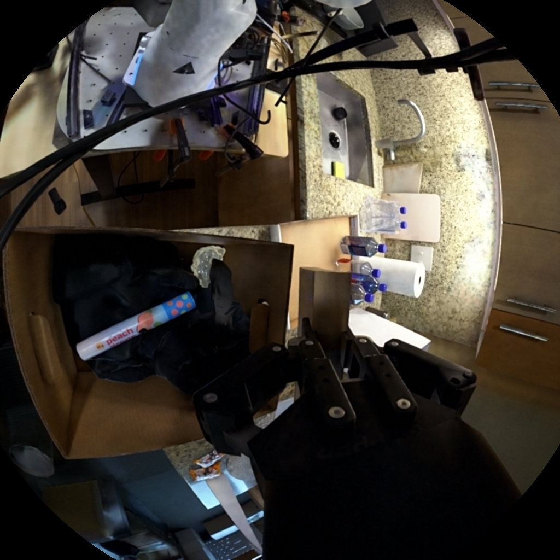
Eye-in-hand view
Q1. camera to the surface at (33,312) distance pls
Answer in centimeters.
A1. 16.6 cm

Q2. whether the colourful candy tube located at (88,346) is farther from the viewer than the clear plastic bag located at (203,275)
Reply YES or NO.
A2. NO

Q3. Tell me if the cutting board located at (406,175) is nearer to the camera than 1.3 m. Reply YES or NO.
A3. YES

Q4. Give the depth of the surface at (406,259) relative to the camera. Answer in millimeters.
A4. 999 mm

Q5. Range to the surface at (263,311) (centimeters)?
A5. 38.5 cm

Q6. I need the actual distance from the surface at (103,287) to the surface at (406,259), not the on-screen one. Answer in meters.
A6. 1.176 m

